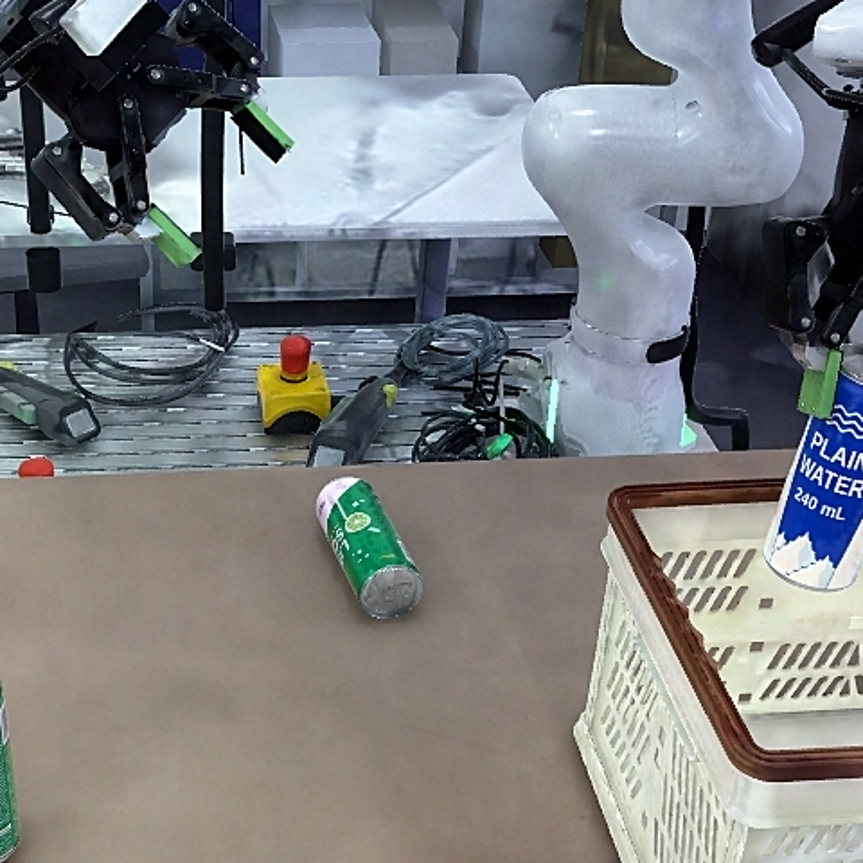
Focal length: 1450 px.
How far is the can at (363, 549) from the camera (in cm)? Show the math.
True size ~ 5.1 cm
Endpoints: (340, 561), (397, 532)
Apparent size = sqrt((397 - 340)**2 + (561 - 532)**2) = 64 px
Depth = focal length * true size / apparent size = 1450 * 5.1 / 64 = 115.5 cm
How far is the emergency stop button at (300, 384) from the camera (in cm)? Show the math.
True size ~ 8.4 cm
Endpoints: (259, 410), (323, 371)
Apparent size = sqrt((323 - 259)**2 + (410 - 371)**2) = 75 px
Depth = focal length * true size / apparent size = 1450 * 8.4 / 75 = 162.4 cm
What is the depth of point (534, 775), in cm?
99.9
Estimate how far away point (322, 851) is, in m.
0.942
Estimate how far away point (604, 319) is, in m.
1.419
